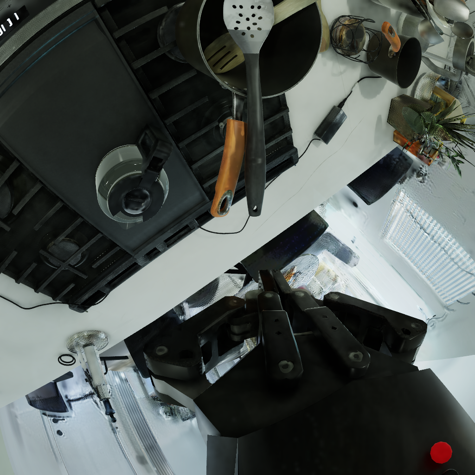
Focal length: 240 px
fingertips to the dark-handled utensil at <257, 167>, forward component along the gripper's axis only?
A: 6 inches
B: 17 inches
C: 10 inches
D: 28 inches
A
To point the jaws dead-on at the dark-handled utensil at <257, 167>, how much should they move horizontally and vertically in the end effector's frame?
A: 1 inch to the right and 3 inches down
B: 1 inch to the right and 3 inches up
B
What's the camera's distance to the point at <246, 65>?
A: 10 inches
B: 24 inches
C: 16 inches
A
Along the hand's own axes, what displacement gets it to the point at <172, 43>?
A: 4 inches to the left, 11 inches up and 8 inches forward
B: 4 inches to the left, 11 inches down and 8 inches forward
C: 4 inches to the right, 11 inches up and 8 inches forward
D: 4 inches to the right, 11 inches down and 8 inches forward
A
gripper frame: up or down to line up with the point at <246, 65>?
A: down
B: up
B
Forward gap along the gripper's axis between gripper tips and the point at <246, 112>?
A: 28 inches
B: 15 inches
B
